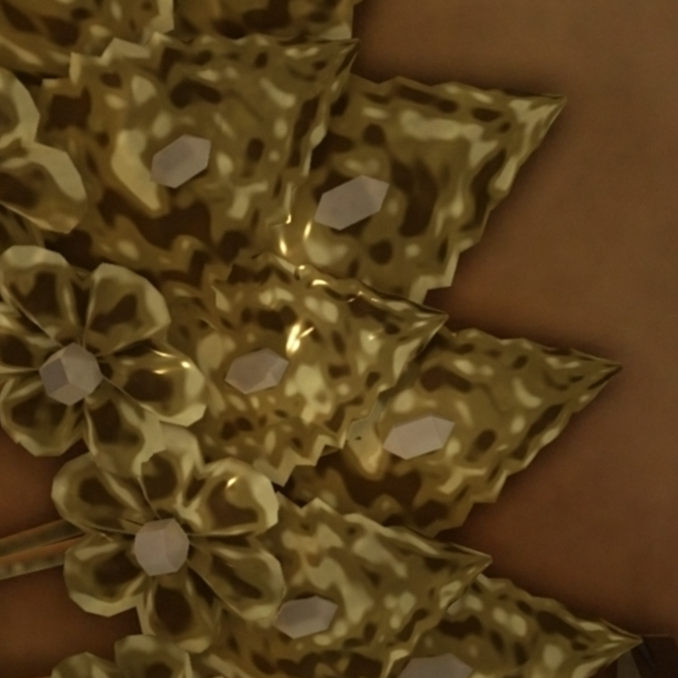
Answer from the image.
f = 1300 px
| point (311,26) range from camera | 13.1 cm. |
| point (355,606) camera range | 13.7 cm. |
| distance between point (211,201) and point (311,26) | 2.1 cm. |
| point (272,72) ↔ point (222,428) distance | 3.8 cm. |
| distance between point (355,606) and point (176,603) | 1.8 cm. |
